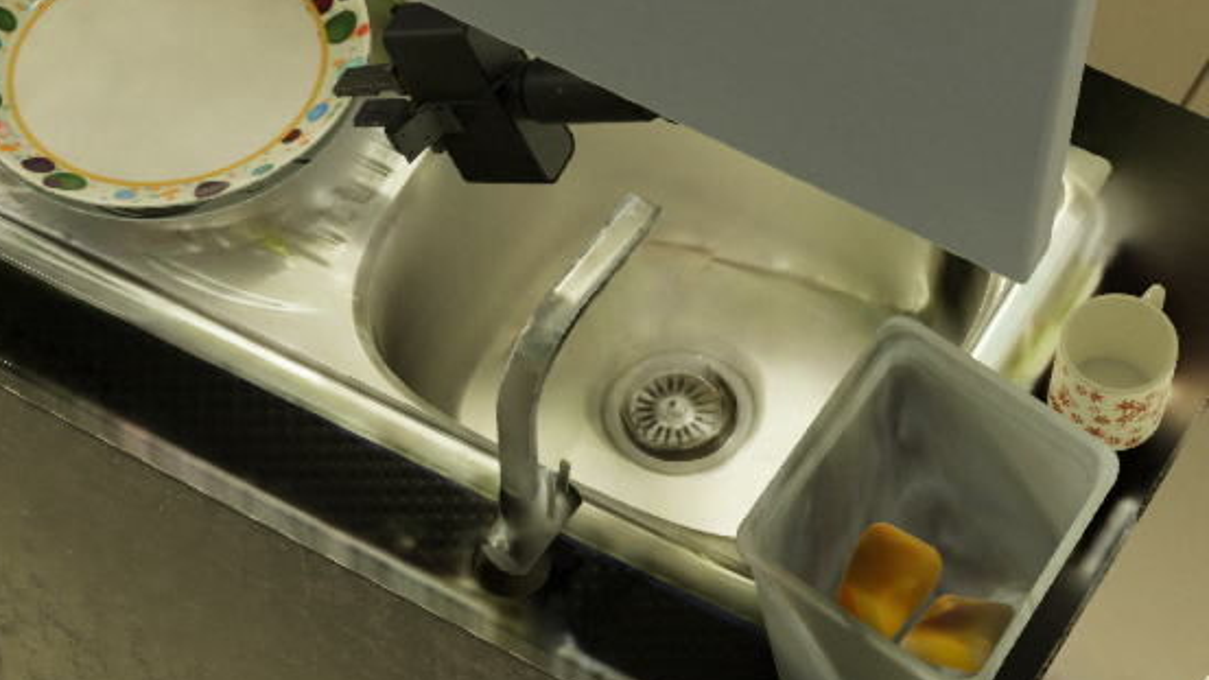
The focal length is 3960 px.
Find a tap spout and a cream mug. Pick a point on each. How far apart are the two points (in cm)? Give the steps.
Tap spout: pixel (606, 252), depth ≈ 254.1 cm
Cream mug: pixel (1116, 383), depth ≈ 274.8 cm
Gap across the image ≈ 37.3 cm
Depth gap = 274.8 − 254.1 = 20.7 cm
Straight-line distance = √(gap across the image² + depth gap²) = √(37.3² + 20.7²) = 42.7 cm
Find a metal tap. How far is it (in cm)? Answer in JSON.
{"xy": [521, 560], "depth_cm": 265.7}
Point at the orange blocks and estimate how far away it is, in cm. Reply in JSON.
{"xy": [956, 643], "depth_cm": 253.6}
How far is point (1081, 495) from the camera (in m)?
2.636
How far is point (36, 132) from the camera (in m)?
2.867
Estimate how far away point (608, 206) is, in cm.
305.8
